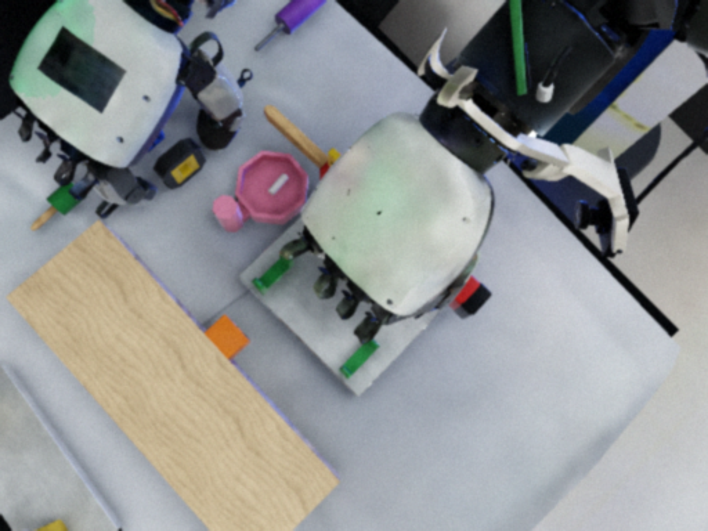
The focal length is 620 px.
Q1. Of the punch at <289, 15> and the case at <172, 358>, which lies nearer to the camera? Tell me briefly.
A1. It's the case.

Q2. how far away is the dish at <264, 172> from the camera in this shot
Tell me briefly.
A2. I'd say 51 cm.

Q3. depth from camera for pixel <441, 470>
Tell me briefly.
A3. 48 cm.

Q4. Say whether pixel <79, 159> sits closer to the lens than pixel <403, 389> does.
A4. yep

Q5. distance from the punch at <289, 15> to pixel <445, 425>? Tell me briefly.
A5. Just about 36 cm.

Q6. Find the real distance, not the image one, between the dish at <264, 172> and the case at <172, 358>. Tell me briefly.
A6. The distance is about 17 cm.

